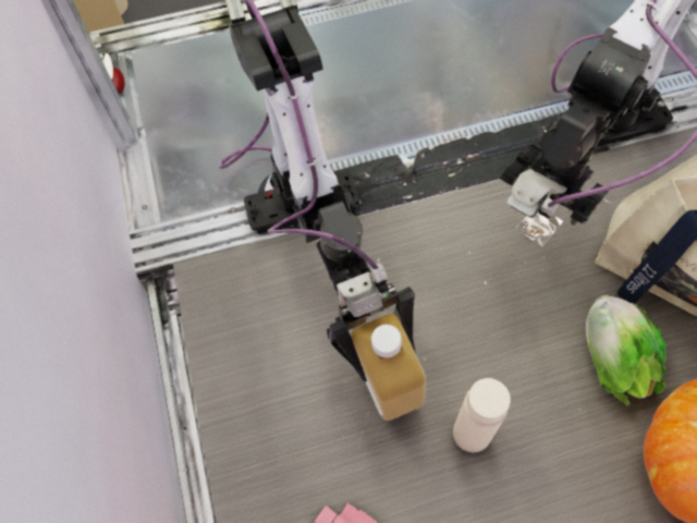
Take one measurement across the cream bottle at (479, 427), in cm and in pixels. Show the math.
Actual size ≈ 5.6 cm
Edge pixels: (457, 416), (494, 435)
Apparent size = √((494 - 457)² + (435 - 416)²) = 42 px
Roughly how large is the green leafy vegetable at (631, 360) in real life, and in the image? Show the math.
Actual size ≈ 16.4 cm
Edge pixels: (610, 296), (644, 397)
Apparent size = √((644 - 610)² + (397 - 296)²) = 107 px
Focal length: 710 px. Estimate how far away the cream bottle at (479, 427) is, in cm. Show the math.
Distance = focal length · actual size / apparent size = 710 · 5.6 / 42 = 94.7 cm
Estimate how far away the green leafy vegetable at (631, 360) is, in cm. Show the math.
Distance = focal length · actual size / apparent size = 710 · 16.4 / 107 = 108.8 cm
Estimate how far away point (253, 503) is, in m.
1.07
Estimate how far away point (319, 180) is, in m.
1.01
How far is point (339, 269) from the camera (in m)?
1.01
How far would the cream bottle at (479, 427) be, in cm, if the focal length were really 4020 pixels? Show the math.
Distance = focal length · actual size / apparent size = 4020 · 5.6 / 42 = 536.0 cm
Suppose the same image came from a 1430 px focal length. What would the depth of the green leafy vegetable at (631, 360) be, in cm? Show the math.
Distance = focal length · actual size / apparent size = 1430 · 16.4 / 107 = 219.2 cm
